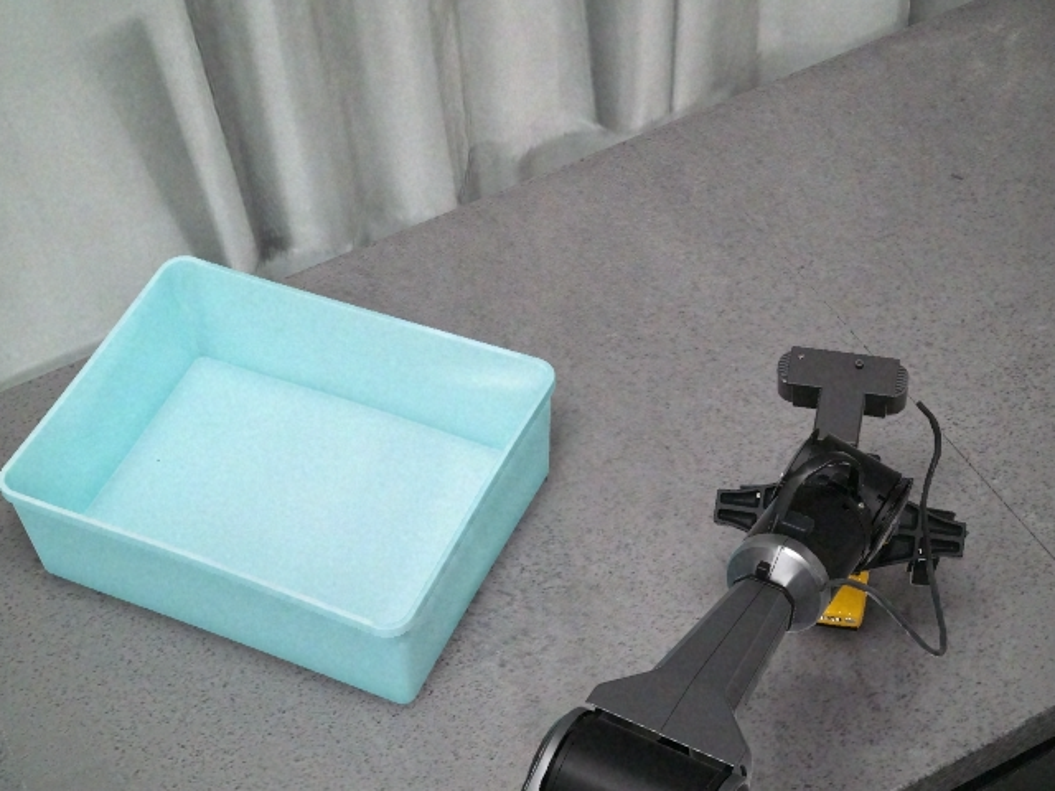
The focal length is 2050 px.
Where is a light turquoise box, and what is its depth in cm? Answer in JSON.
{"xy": [335, 424], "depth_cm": 152.2}
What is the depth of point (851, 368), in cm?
126.3
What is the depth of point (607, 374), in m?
1.538
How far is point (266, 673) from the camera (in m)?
1.384
